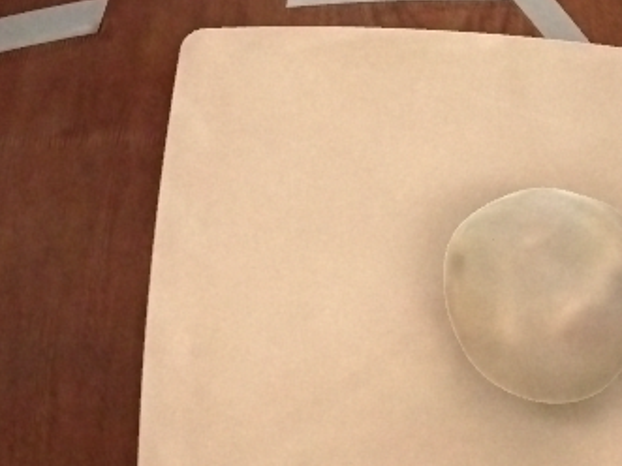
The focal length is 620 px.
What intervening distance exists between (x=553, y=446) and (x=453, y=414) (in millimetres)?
29

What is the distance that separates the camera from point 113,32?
1.032 feet

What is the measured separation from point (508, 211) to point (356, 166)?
53 mm

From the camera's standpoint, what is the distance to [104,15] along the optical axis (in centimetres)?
31.9

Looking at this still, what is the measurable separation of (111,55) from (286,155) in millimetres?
181

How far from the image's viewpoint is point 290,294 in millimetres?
165

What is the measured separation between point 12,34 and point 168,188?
0.221m

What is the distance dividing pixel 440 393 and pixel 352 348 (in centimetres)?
2.6

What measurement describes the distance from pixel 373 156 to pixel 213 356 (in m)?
0.070

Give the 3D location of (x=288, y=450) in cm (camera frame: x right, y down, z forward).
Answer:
(-0.6, 5.6, 15.3)

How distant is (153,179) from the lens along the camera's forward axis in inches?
11.33

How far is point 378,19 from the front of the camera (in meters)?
0.306

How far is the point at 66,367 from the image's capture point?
0.265 m

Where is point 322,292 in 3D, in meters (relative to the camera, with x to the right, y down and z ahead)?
(0.003, 0.016, 0.164)

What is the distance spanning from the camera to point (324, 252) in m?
0.167

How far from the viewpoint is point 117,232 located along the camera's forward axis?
11.08 inches

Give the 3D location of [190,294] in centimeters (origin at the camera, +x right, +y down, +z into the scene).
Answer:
(-3.3, 1.6, 16.7)

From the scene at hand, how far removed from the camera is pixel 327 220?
0.557 feet
